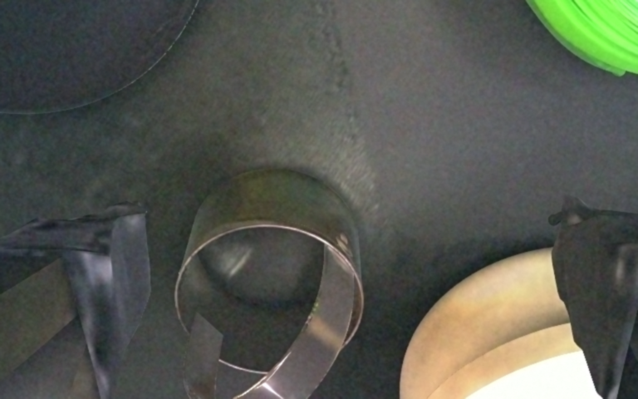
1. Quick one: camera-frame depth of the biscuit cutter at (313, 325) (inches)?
About 7 inches.
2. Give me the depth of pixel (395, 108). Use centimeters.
22 centimeters.
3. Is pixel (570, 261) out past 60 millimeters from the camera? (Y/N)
Y
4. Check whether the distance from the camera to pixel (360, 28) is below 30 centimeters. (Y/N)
Y
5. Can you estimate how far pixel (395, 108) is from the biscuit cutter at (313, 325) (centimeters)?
Roughly 7 centimeters.
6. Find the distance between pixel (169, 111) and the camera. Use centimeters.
The camera is 22 centimeters from pixel (169, 111).
